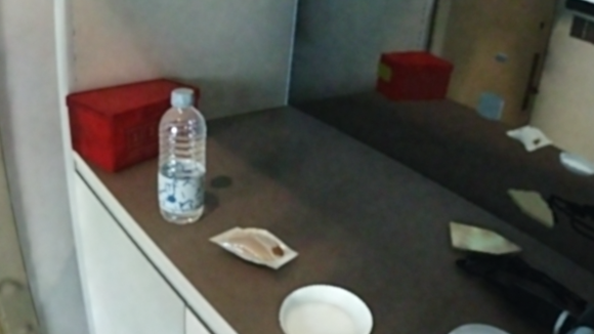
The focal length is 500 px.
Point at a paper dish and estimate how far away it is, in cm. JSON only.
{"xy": [338, 317], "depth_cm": 56.9}
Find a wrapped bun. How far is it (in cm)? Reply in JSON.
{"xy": [255, 243], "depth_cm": 61.9}
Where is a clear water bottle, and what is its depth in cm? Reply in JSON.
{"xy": [189, 170], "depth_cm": 67.6}
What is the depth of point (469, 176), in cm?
82.8
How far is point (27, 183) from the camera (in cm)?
95.7
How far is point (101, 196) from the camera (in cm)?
84.6
